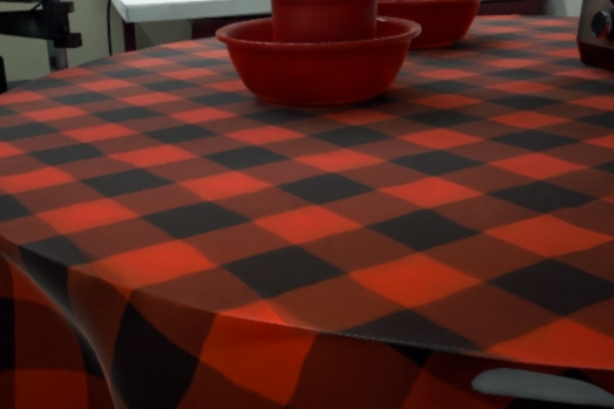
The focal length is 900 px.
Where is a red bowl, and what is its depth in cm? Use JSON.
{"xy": [260, 61], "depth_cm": 66.4}
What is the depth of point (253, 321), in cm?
34.0
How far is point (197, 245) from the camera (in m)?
0.420
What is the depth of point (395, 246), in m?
0.410
